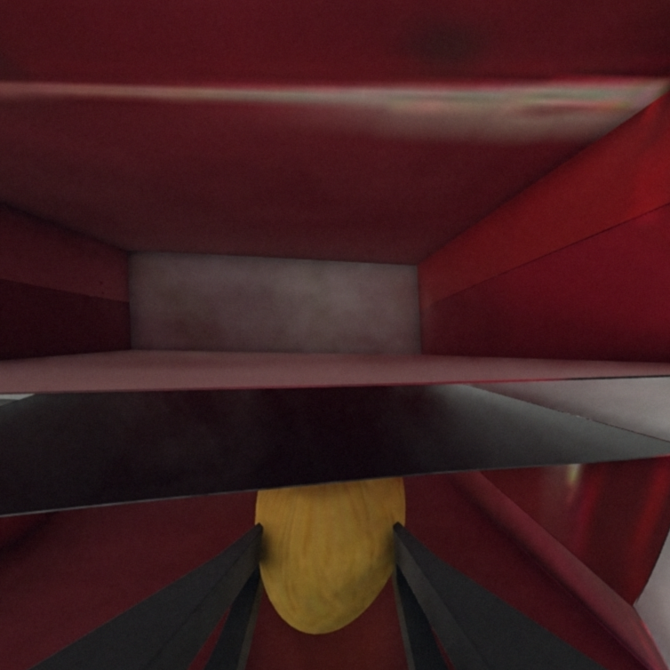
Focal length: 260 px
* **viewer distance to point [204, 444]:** 10cm.
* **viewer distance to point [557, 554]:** 11cm.
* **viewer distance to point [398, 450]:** 9cm.
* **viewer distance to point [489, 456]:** 8cm.
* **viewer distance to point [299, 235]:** 19cm.
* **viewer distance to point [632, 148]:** 8cm.
